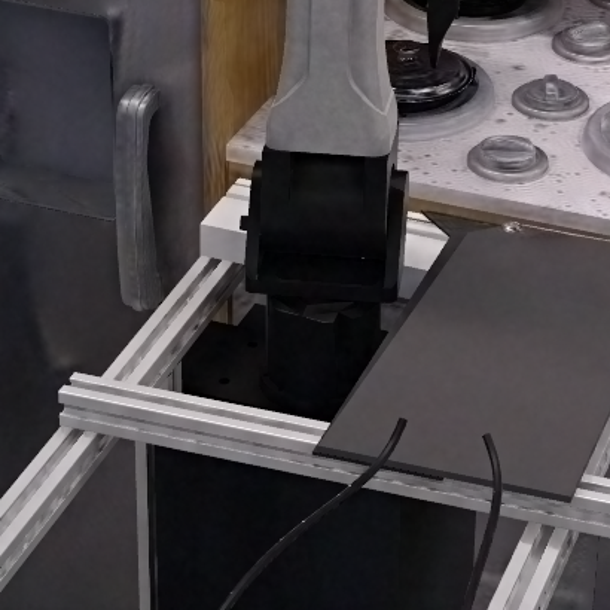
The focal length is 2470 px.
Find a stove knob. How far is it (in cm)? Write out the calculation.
Pixel: (503, 158)
Endpoints: (477, 152), (535, 152)
Apparent span = 535 - 477 = 58 px
True span ≈ 3.7 cm
Depth = focal length × true span / apparent span = 2470 × 3.7 / 58 = 157.6 cm
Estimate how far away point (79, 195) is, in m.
1.71
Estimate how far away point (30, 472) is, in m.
1.19
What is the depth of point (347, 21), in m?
1.26
